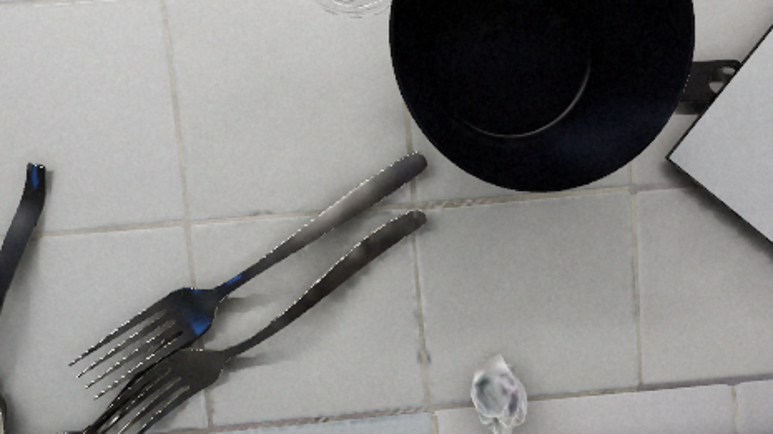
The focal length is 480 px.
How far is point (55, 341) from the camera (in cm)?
23.6
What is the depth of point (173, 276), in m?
0.235
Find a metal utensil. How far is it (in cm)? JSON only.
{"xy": [35, 185], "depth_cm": 22.7}
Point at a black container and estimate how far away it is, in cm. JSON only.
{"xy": [592, 32], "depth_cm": 18.6}
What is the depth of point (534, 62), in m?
0.188
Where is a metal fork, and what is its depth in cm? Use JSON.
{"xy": [196, 305], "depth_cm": 22.9}
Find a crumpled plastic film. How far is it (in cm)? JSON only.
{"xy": [497, 378], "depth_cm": 21.5}
